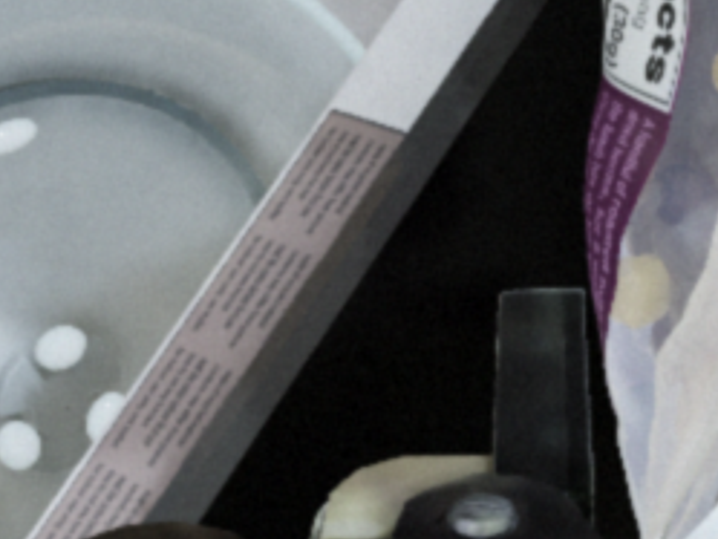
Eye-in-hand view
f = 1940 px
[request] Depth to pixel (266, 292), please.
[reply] About 284 millimetres from the camera.
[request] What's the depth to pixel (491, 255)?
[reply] The depth is 285 millimetres.
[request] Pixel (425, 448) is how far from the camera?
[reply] The camera is 287 millimetres from pixel (425, 448).
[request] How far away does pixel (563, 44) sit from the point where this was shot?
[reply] It's roughly 283 millimetres from the lens.
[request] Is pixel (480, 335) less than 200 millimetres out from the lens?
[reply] No
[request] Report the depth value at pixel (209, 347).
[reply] Maybe 284 millimetres.
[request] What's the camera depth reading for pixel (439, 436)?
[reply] It's roughly 288 millimetres from the lens.
